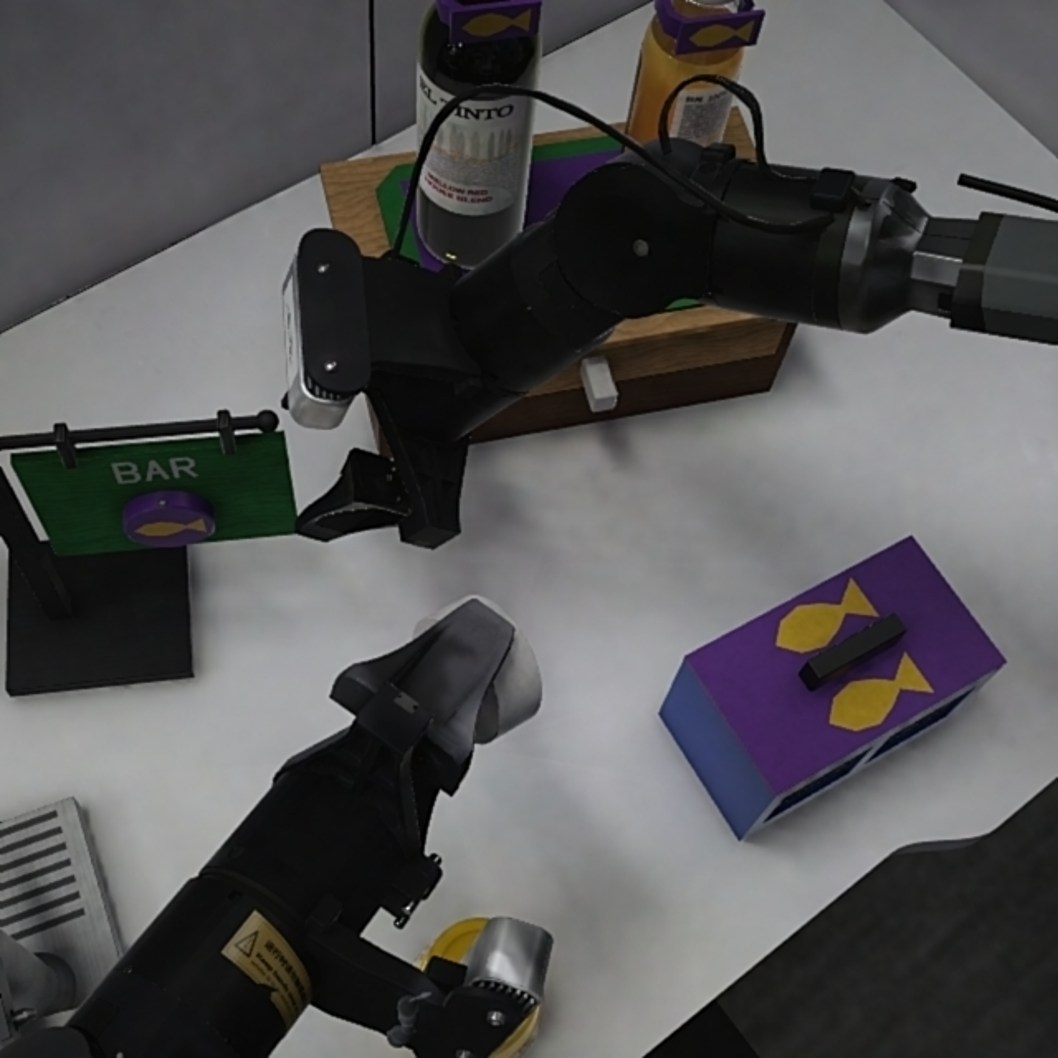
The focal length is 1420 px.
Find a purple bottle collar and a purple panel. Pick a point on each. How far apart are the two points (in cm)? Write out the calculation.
Purple bottle collar: pixel (696, 38), depth ≈ 68.9 cm
Purple panel: pixel (855, 629), depth ≈ 74.4 cm
Offset across the image ≈ 30.3 cm
Depth offset = 74.4 − 68.9 = 5.5 cm
Distance = √(offset across the image² + depth offset²) = √(30.3² + 5.5²) = 30.8 cm
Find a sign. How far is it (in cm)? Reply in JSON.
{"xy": [111, 633], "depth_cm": 79.5}
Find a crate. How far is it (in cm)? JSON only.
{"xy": [741, 794], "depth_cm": 74.4}
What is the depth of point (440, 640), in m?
0.524
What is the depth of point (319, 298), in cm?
57.0
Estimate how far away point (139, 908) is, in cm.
74.1
